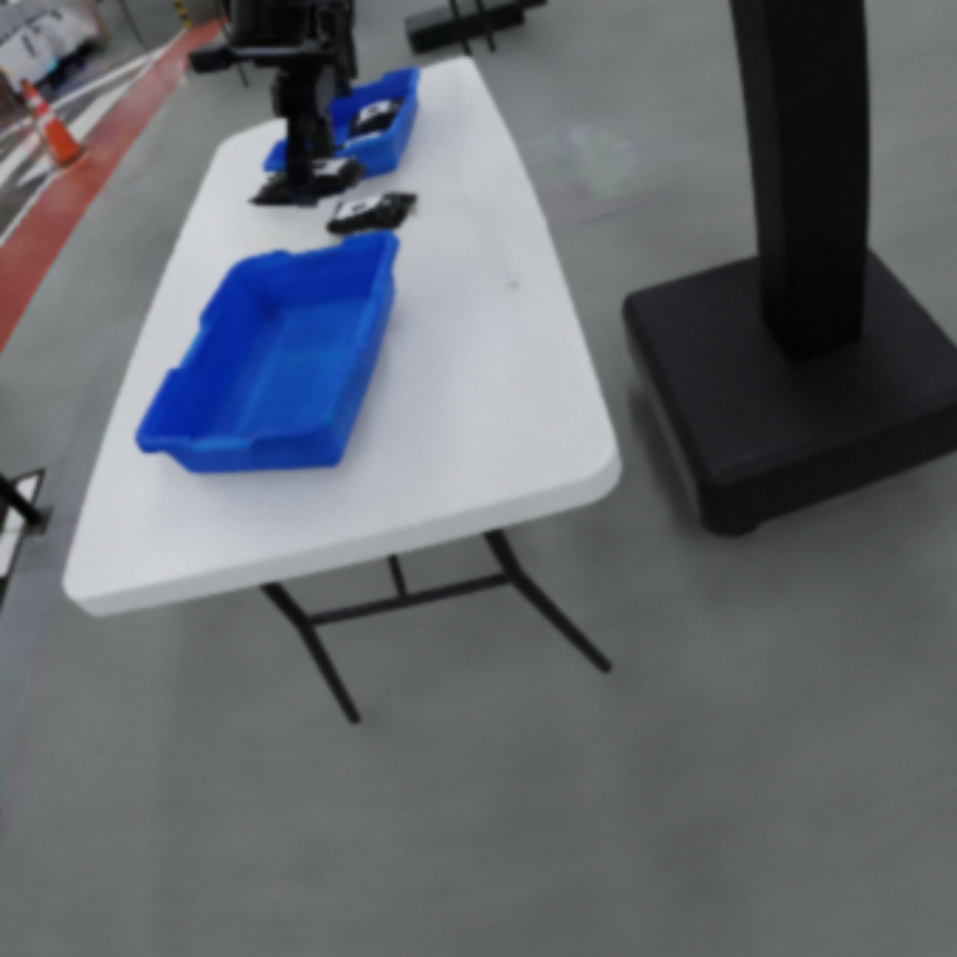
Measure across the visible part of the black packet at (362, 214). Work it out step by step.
Physical size ≈ 11.3 cm
Endpoints: (329, 220), (407, 207)
Size in the image = √((407 − 329)² + (220 − 207)²) = 79 px
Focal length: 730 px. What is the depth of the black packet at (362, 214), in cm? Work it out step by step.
Depth = focal length × physical size ÷ size in the image = 730 × 11.3 ÷ 79 = 104.4 cm
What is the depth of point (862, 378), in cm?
118.4
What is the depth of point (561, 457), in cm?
62.6
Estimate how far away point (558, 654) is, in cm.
127.4
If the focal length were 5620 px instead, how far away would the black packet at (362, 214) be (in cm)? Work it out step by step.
Depth = focal length × physical size ÷ size in the image = 5620 × 11.3 ÷ 79 = 803.9 cm
